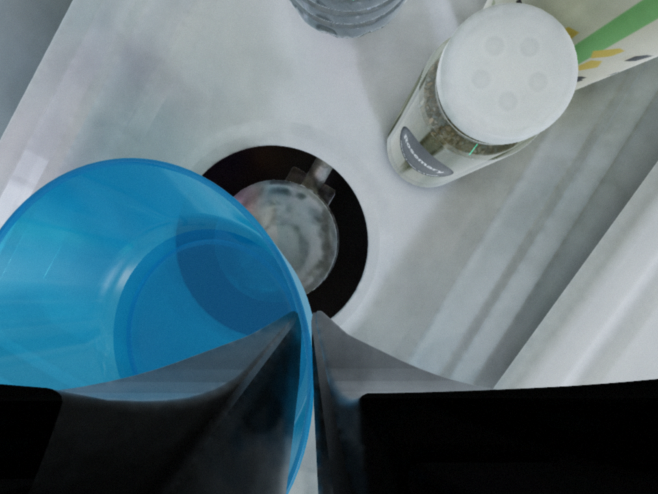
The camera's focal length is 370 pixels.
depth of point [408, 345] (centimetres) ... 19.8
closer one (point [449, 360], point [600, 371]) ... point [600, 371]
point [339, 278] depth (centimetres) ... 25.3
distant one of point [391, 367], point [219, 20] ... point [219, 20]
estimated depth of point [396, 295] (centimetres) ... 19.8
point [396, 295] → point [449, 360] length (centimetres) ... 4.1
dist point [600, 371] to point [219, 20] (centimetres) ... 23.1
